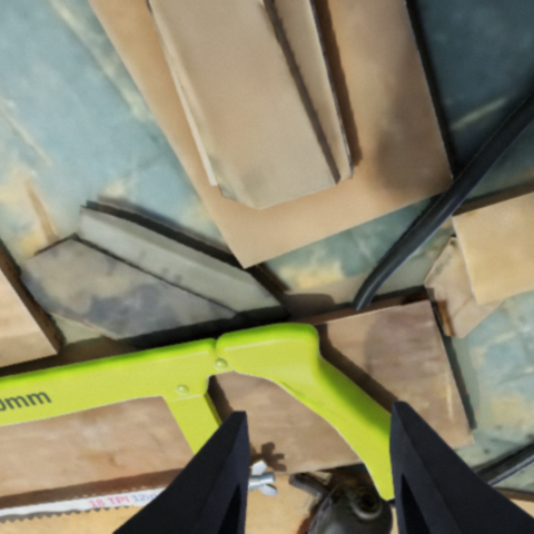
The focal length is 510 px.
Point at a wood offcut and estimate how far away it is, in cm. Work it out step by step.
Position in the image: (244, 59)
Endpoints: (191, 112), (299, 71)
Span in pixels = √((299 − 191)² + (112 − 71)²) = 116 px
True span ≈ 3.7 cm
Depth = focal length × true span / span in pixels = 510 × 3.7 / 116 = 16.3 cm
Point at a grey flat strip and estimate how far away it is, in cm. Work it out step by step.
Position in the image: (245, 298)
Endpoints: (79, 216), (289, 317)
Span in pixels = √((289 − 79)² + (317 − 216)²) = 233 px
True span ≈ 9.9 cm
Depth = focal length × true span / span in pixels = 510 × 9.9 / 233 = 21.7 cm
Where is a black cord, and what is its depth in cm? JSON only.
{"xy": [480, 162], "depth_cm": 18.3}
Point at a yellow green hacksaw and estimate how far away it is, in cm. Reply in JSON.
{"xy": [43, 398], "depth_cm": 24.2}
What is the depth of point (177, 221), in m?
0.215
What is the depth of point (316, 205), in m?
0.201
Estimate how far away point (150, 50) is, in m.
0.172
